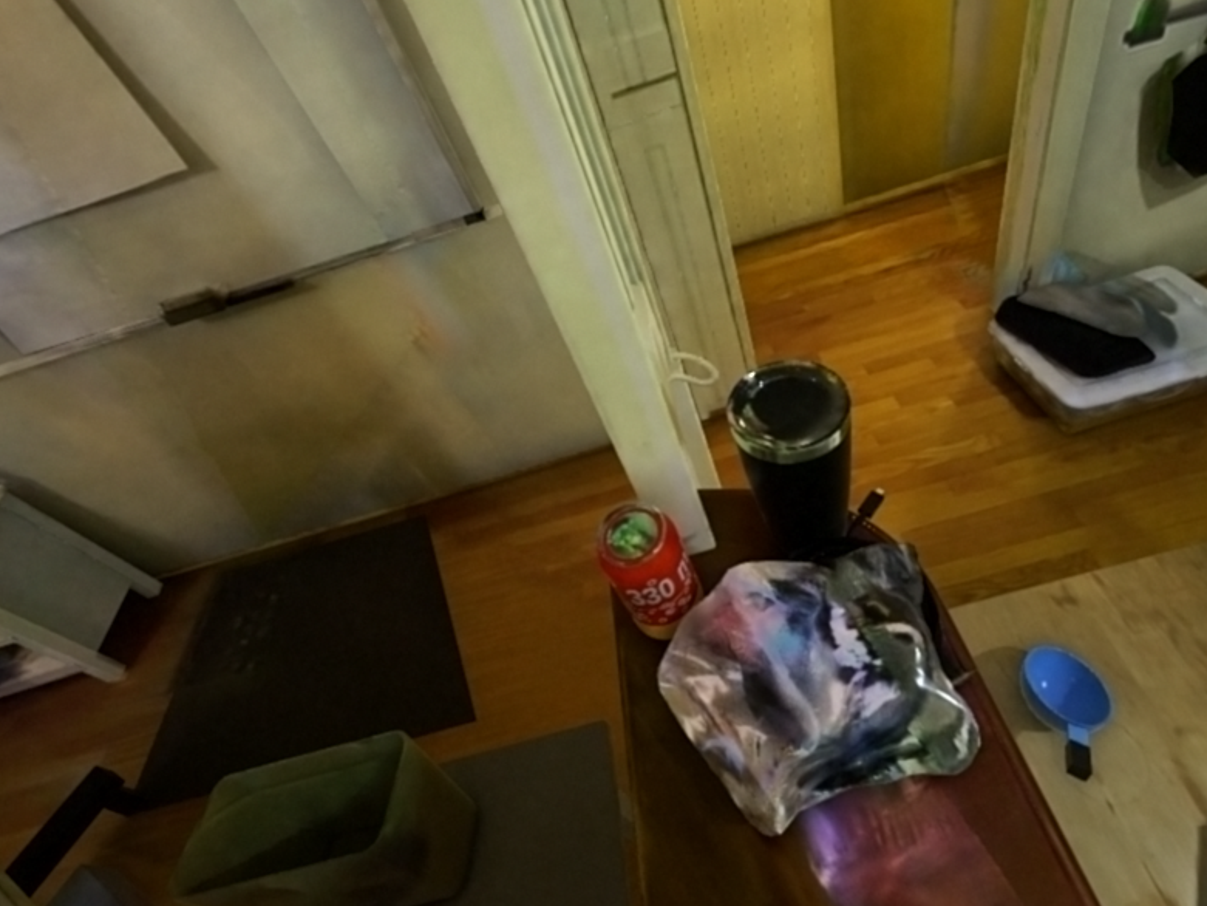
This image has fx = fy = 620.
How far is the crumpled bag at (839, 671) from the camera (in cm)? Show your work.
True size: about 19.6 cm
Opposite edges: (698, 749), (939, 618)
Size in pixels = sqrt((939 - 698)^2 + (749 - 618)^2) = 274 px
Distance from the camera = focal length * true size / size in pixels = 620 * 19.6 / 274 = 44.4 cm
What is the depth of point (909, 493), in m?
1.712
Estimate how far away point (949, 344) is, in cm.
205.2
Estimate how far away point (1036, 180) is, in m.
1.656
